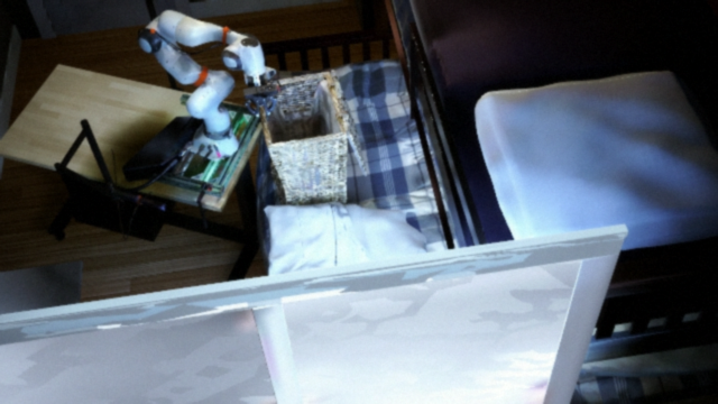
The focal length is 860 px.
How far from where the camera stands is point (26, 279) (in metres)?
3.613

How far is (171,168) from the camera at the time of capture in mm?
3894

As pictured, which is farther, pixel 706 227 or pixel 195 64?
pixel 195 64

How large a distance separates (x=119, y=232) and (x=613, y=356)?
9.221 ft

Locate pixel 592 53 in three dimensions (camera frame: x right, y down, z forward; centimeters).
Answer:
(77.1, -49.0, 284.0)

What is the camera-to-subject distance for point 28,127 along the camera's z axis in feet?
13.517

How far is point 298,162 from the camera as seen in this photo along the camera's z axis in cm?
351.9

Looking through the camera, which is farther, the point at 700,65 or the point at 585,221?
the point at 700,65

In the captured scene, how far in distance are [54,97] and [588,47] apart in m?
2.651

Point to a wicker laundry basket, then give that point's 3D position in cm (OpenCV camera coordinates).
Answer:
[312,168], at (-19.3, -13.7, 356.8)

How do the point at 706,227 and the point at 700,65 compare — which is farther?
the point at 700,65

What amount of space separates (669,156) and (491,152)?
509 mm

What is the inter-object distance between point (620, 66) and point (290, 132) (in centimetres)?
151.7

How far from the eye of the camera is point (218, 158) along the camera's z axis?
3.888 metres

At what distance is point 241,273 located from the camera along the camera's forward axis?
4324mm

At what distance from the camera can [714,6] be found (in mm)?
2951

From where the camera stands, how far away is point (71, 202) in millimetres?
4635

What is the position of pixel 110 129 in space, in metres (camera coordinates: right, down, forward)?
(-1.182, -0.344, 4.095)
